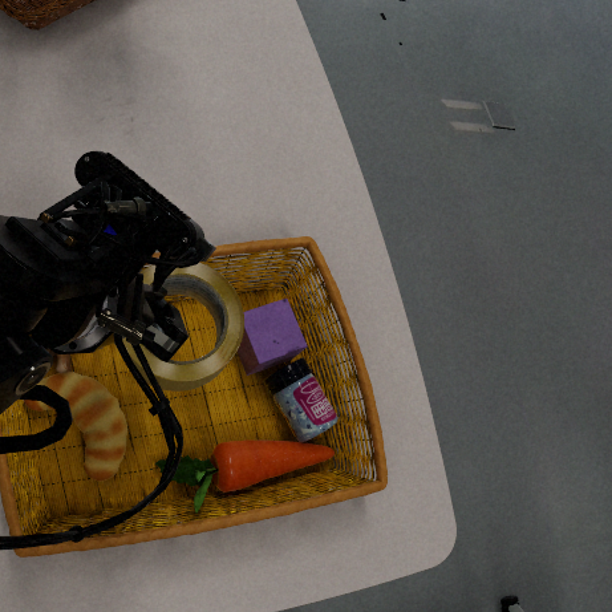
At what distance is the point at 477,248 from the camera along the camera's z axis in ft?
5.962

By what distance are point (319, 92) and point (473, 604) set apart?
53.44 inches

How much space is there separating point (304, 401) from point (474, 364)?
117.5cm

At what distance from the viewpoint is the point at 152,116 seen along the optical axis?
73.3 cm

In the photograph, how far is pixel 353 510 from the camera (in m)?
0.646

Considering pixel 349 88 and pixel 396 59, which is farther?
pixel 396 59

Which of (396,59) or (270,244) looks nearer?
(270,244)

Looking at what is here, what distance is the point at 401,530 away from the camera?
25.86 inches

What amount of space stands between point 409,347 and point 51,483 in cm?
46.0

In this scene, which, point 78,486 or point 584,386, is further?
point 584,386

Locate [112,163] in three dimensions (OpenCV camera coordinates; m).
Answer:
(-0.110, -0.084, 0.318)

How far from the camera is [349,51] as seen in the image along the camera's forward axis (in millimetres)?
1946

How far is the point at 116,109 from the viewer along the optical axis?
0.720 meters

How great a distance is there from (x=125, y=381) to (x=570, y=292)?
1720mm

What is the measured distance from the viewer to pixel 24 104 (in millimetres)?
681

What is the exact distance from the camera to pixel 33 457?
541 millimetres

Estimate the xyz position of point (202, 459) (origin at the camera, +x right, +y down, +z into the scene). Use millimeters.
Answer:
(-110, 166, 606)
